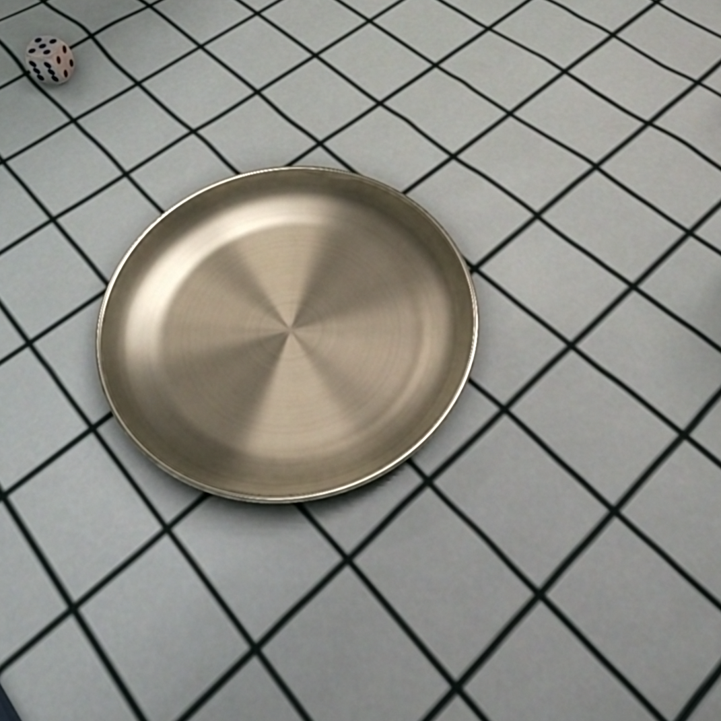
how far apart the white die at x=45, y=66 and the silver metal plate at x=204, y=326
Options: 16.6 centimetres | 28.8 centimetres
16.6 centimetres
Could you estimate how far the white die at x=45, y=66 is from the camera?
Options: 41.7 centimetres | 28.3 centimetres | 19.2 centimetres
28.3 centimetres
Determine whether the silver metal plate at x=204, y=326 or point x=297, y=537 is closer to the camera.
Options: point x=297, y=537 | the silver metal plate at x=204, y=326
point x=297, y=537
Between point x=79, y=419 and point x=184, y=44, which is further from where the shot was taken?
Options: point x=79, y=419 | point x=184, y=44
point x=184, y=44
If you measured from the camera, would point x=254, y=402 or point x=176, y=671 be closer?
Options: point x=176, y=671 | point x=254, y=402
point x=176, y=671
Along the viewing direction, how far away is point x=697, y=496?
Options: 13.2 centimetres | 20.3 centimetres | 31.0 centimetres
20.3 centimetres
